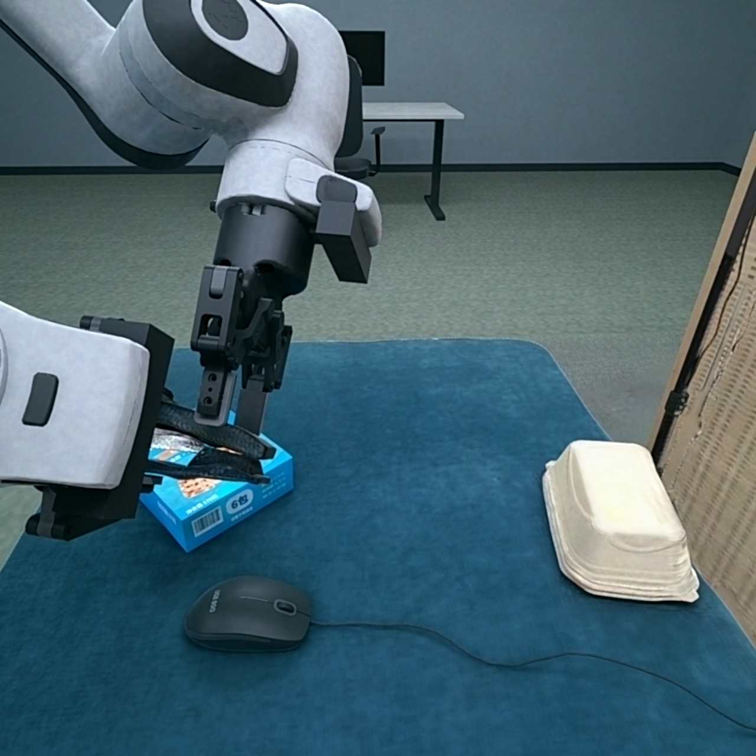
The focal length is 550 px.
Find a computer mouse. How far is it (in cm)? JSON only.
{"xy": [252, 626], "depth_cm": 45.8}
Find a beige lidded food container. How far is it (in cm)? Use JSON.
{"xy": [622, 528], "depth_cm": 50.8}
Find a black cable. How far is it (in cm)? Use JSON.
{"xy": [420, 627], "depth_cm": 47.9}
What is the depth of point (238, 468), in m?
0.39
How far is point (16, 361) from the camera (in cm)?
22.3
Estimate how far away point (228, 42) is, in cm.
36.9
